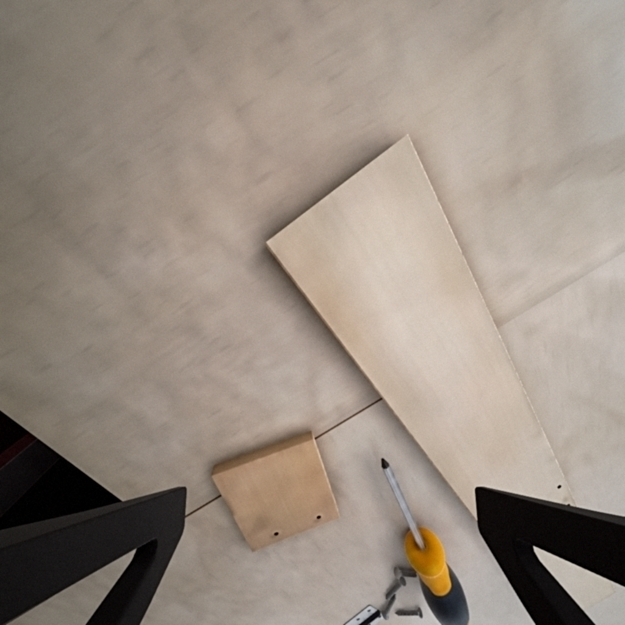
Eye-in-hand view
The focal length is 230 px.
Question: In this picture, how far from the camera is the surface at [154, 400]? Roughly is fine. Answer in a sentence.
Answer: Measured from the camera, the surface at [154, 400] is 13 cm away.

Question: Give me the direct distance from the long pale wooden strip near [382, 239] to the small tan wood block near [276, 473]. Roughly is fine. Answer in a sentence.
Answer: The long pale wooden strip near [382, 239] and the small tan wood block near [276, 473] sit about 16 cm from each other.

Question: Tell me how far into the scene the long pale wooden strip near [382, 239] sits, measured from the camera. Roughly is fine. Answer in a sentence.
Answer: Looking through the camera, the long pale wooden strip near [382, 239] is about 12 cm away.

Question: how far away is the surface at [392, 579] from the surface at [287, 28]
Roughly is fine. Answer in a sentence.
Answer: From the surface at [287, 28] to the surface at [392, 579] it is 40 cm.

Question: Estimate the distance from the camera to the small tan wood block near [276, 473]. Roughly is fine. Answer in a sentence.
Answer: As far as I can tell, the small tan wood block near [276, 473] is 15 cm from the camera.

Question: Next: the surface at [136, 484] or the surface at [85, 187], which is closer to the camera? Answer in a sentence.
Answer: Of the surface at [85, 187] and the surface at [136, 484], the one nearer the lens is the surface at [85, 187].

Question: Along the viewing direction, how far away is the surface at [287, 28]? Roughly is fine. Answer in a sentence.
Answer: The distance between the lens and the surface at [287, 28] is 10 cm.

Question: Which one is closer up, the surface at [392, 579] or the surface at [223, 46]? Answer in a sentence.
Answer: Between the surface at [392, 579] and the surface at [223, 46], the lens is nearest to the surface at [223, 46].

